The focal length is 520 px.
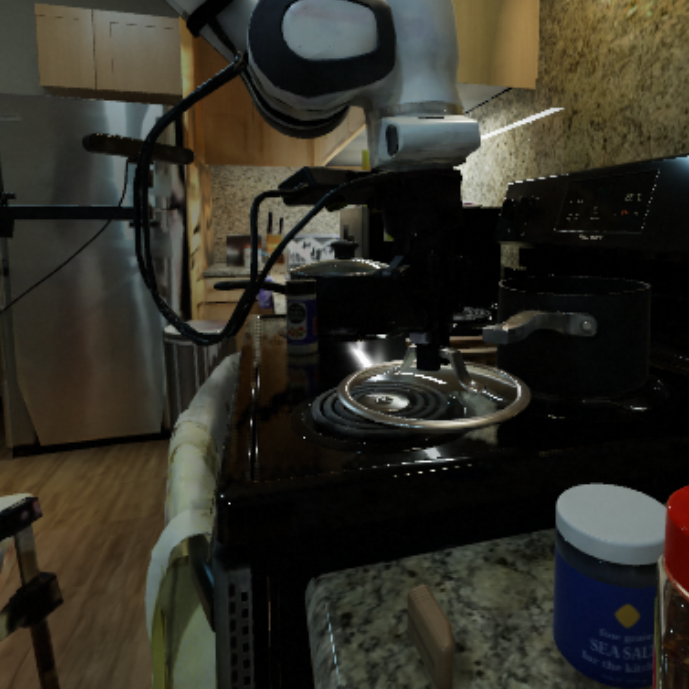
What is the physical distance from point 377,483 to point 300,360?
0.38 m

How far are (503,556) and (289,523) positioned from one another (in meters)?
0.16

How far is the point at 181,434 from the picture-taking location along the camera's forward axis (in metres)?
0.68

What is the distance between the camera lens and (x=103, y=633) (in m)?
1.67

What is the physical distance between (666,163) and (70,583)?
6.636ft

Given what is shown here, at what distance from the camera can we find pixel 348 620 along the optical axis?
0.36m

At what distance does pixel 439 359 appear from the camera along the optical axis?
1.520 feet

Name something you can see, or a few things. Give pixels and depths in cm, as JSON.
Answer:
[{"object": "dark grey pot", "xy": [574, 326], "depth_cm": 50.1}, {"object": "glass lid", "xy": [421, 404], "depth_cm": 43.3}]

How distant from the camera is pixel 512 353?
564 millimetres

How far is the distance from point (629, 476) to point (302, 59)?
433 millimetres

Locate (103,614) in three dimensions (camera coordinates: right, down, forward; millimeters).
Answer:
(-652, 741, 1738)

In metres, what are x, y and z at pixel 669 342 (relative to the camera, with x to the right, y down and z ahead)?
(0.457, -0.002, 0.669)

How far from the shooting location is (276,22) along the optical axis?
1.181 ft

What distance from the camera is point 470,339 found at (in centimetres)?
82.0

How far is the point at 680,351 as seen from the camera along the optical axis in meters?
0.65

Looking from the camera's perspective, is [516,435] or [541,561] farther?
[516,435]

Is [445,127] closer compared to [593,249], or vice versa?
[445,127]

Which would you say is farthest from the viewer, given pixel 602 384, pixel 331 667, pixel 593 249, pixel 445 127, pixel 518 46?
pixel 518 46
